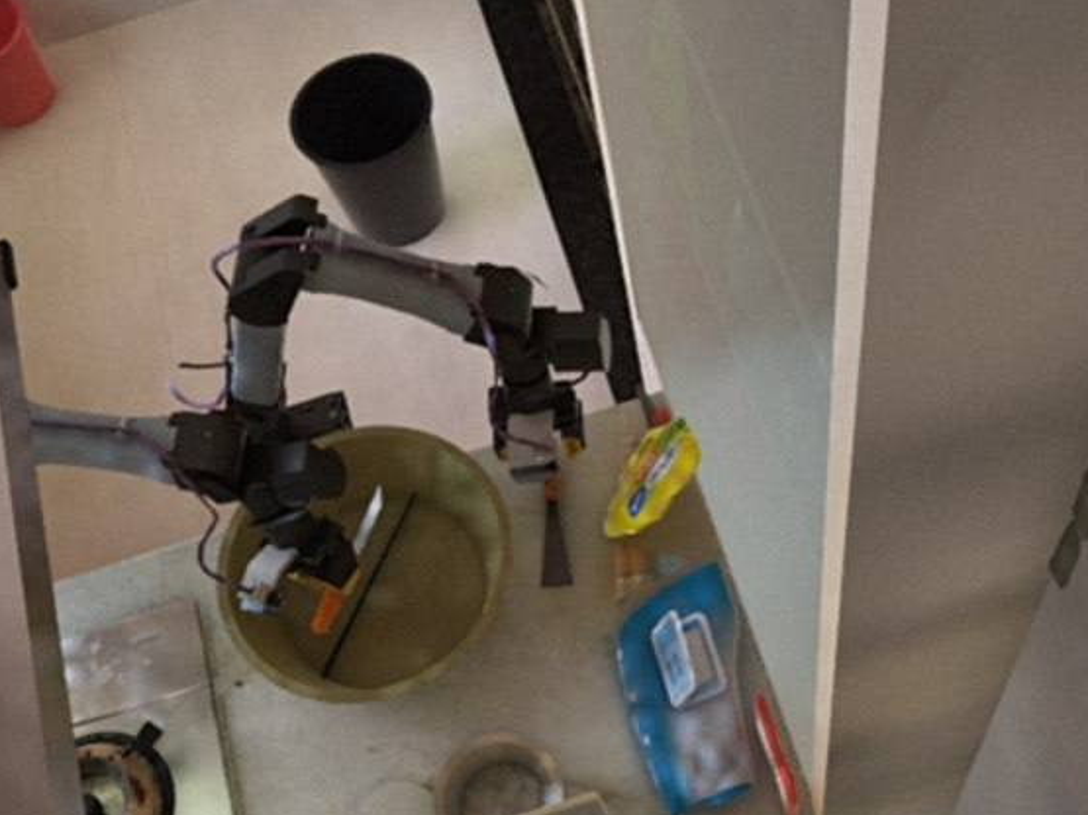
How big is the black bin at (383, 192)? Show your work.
Real size ≈ 35.4 cm
Opposite edges: (327, 64), (438, 223)
Size in the image = √((438 − 327)² + (223 − 64)²) = 194 px
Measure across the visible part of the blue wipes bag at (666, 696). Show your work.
Real size ≈ 12.7 cm
Opposite edges: (629, 707), (734, 677)
Size in the image = √((734 − 629)² + (707 − 677)²) = 109 px
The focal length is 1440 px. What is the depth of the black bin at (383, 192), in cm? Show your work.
Depth = focal length × real size ÷ size in the image = 1440 × 35.4 ÷ 194 = 262.8 cm
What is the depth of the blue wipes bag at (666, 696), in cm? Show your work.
Depth = focal length × real size ÷ size in the image = 1440 × 12.7 ÷ 109 = 167.8 cm
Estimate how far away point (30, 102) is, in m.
3.06
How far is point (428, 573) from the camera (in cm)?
174.6
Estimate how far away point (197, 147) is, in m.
3.02
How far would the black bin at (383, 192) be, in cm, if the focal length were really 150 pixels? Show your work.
Depth = focal length × real size ÷ size in the image = 150 × 35.4 ÷ 194 = 27.4 cm
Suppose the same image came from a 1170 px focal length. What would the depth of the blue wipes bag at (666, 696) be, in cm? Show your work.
Depth = focal length × real size ÷ size in the image = 1170 × 12.7 ÷ 109 = 136.3 cm
